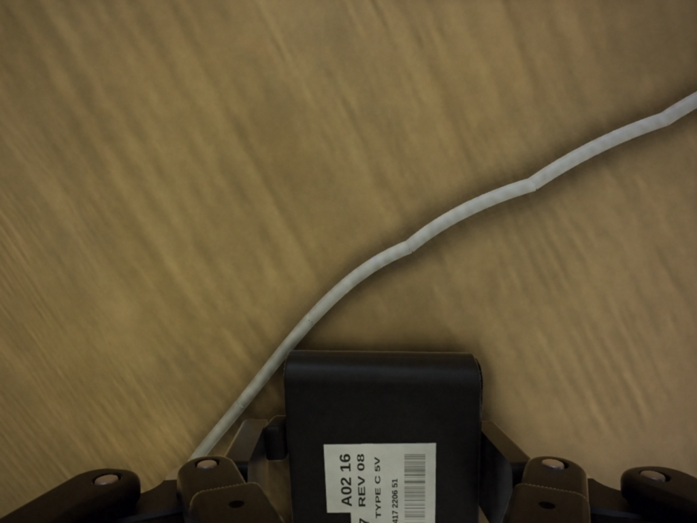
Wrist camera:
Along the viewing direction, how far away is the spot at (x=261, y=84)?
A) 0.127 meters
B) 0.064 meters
A)
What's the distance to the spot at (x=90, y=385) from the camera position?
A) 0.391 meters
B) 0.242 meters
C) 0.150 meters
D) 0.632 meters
C)
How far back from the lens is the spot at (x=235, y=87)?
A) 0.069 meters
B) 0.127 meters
B)
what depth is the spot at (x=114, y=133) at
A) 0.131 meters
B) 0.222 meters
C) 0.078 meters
A)
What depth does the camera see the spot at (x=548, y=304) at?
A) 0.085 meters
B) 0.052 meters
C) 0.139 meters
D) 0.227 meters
C)
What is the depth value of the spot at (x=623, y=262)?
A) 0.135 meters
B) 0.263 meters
A)
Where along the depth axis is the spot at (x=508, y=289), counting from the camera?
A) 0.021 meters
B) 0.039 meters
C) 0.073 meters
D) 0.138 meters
D)
